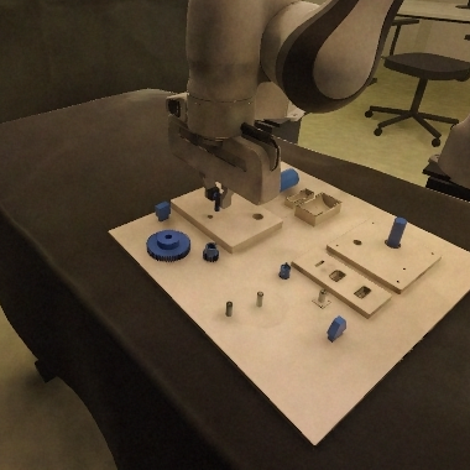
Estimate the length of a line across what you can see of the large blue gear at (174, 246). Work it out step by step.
True size ≈ 6.2 cm
Edge pixels: (145, 246), (190, 246)
Size in the image = 190 - 145 = 45 px
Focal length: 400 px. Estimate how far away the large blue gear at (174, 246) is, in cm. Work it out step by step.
Distance from the camera = focal length · true size / size in the image = 400 · 6.2 / 45 = 55.1 cm
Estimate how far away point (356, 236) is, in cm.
57.4
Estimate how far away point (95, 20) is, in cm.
150.2
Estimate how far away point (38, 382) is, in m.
1.200
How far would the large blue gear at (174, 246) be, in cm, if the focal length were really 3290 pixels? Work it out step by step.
Distance from the camera = focal length · true size / size in the image = 3290 · 6.2 / 45 = 453.3 cm
